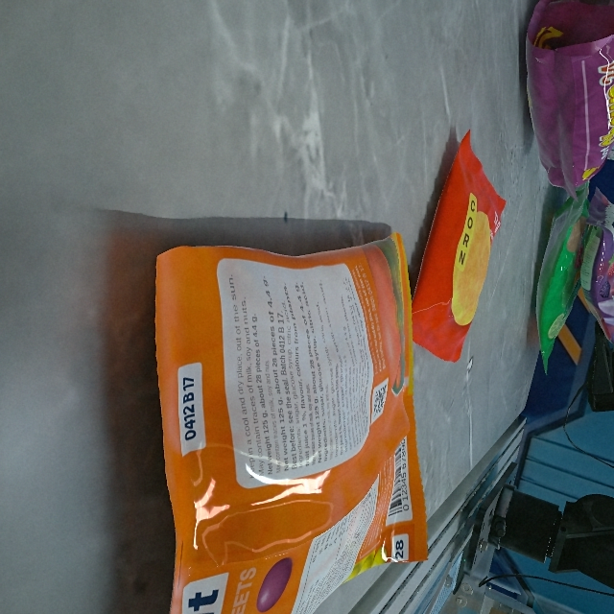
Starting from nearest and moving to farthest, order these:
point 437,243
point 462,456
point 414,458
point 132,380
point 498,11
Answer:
point 132,380, point 414,458, point 437,243, point 498,11, point 462,456

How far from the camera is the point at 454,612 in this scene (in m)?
0.720

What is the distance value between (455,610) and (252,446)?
699 millimetres

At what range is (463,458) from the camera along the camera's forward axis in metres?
0.527

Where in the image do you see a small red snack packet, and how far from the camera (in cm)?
(464, 188), 29.2 cm

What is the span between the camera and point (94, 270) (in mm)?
119

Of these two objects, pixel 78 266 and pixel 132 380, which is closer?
pixel 78 266

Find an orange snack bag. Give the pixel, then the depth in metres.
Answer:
(275, 352), 0.144 metres

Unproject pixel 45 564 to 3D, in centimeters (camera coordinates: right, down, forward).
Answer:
(-5.4, 5.3, 12.5)

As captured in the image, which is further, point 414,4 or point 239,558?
point 414,4

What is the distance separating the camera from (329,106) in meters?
0.184

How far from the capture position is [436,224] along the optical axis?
28.3 cm

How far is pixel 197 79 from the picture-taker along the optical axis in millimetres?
132

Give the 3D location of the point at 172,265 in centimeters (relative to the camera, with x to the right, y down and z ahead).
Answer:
(-2.7, -0.9, 12.3)

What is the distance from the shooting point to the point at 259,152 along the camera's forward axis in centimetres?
15.8

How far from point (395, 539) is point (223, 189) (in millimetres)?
170

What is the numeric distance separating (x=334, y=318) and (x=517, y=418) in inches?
33.14

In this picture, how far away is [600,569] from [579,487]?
12.55 inches

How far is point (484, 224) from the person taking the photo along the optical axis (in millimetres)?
315
